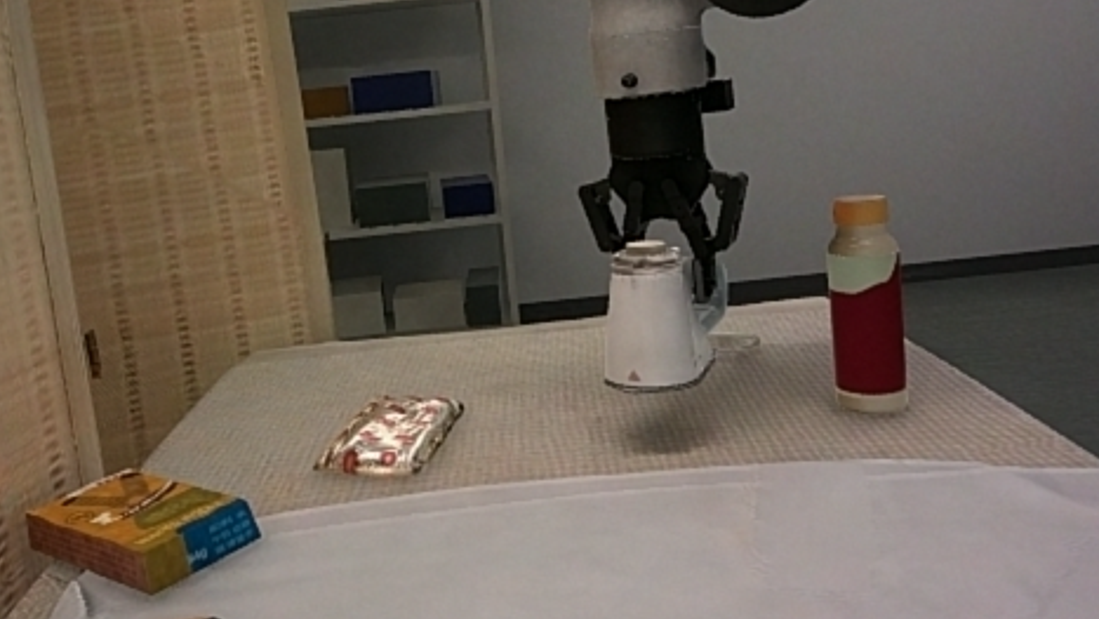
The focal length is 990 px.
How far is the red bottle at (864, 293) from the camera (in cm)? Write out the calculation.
Actual span ≈ 14.8 cm
Endpoints: (861, 226), (871, 413)
Span in the image = √((871 − 861)² + (413 − 226)²) = 187 px
Distance = focal length × actual span / span in the image = 990 × 14.8 / 187 = 78.4 cm
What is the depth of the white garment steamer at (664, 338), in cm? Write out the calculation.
Actual span ≈ 10.8 cm
Endpoints: (660, 392), (672, 247)
Span in the image = √((672 − 660)² + (392 − 247)²) = 145 px
Distance = focal length × actual span / span in the image = 990 × 10.8 / 145 = 73.7 cm
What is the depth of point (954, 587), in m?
0.53
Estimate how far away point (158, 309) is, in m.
1.20
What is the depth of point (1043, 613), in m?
0.49
